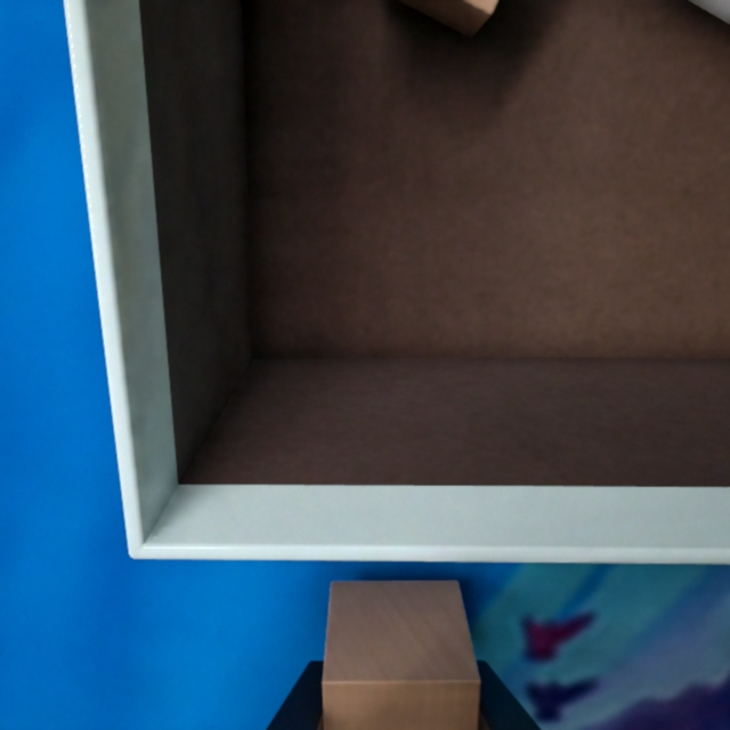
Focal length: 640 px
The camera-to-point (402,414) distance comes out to 0.109 m.
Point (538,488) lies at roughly 0.086 m from the camera.
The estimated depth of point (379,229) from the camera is 0.130 m.
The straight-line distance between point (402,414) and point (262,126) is 0.063 m.
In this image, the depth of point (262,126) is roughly 0.124 m.
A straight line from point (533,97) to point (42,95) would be 0.095 m long.
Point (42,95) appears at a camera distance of 0.124 m.
